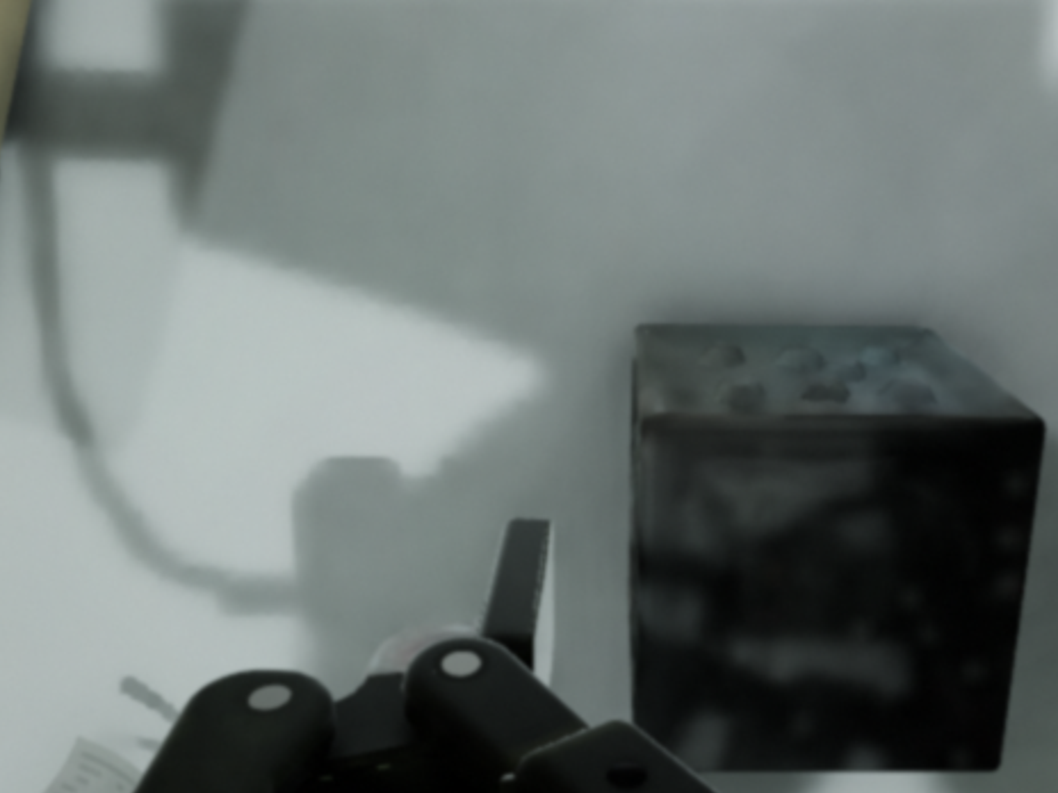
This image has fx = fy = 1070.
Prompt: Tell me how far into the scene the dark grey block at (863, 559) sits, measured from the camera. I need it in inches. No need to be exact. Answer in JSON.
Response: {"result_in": 6}

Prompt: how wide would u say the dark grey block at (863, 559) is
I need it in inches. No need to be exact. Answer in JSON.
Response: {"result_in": 2}

